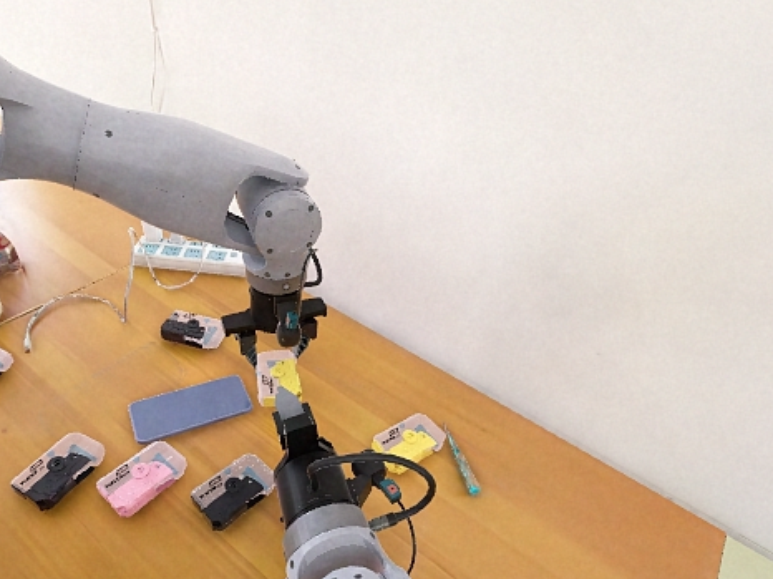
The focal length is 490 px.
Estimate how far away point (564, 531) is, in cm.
62.0
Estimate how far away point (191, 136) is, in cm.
45.5
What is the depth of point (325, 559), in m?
0.40
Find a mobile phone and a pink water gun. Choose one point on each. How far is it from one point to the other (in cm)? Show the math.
Mobile phone: at (189, 400), depth ~ 70.2 cm
Pink water gun: at (145, 478), depth ~ 59.1 cm
Difference in the image plane ~ 8.4 cm
Depth difference = 70.2 - 59.1 = 11.1 cm
Distance = sqrt(difference in the image plane**2 + depth difference**2) = sqrt(8.4**2 + 11.1**2) = 13.9 cm
